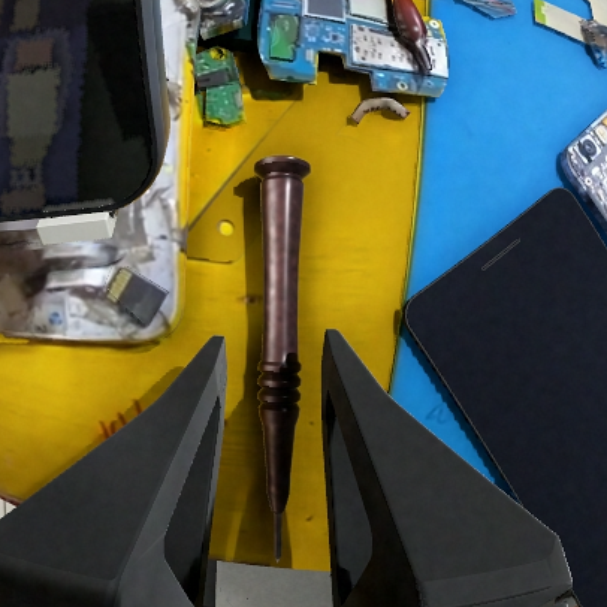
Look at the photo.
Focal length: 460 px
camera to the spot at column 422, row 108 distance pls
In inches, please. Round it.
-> 6 inches
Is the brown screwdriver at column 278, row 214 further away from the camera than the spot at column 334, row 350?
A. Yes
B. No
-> A. Yes
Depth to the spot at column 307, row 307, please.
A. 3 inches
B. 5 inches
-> B. 5 inches
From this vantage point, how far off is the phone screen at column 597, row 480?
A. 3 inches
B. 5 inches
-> B. 5 inches
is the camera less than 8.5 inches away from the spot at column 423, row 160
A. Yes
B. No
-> A. Yes
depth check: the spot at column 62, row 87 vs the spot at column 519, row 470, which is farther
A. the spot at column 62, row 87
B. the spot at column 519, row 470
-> B. the spot at column 519, row 470
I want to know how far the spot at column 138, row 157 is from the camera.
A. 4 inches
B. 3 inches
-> B. 3 inches
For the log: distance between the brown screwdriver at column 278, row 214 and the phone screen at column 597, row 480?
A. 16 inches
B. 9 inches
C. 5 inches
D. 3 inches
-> C. 5 inches
